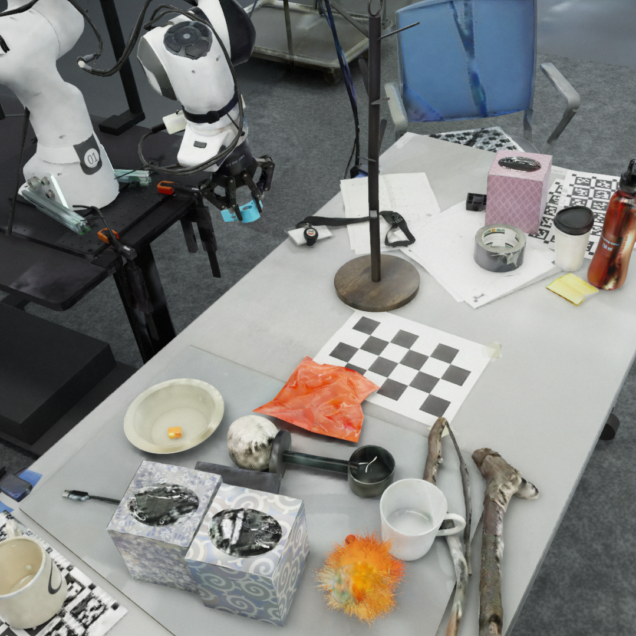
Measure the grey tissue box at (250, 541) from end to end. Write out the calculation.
Actual span: about 16.7 cm
Edge pixels: (232, 613), (264, 491)
Span in the image = sqrt((264 - 232)^2 + (613 - 491)^2) = 126 px
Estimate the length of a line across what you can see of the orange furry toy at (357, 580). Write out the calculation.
Actual span: about 10.0 cm
Edge pixels: (349, 611), (372, 533)
Span in the image = sqrt((372 - 349)^2 + (611 - 533)^2) = 81 px
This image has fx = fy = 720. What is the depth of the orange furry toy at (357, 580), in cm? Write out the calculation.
Depth = focal length * actual span / span in the image = 720 * 10.0 / 81 = 88.9 cm
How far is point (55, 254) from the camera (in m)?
1.42
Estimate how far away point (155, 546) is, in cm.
89.0
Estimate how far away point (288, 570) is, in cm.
89.8
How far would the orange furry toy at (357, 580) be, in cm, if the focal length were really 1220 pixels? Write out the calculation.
Depth = focal length * actual span / span in the image = 1220 * 10.0 / 81 = 150.6 cm
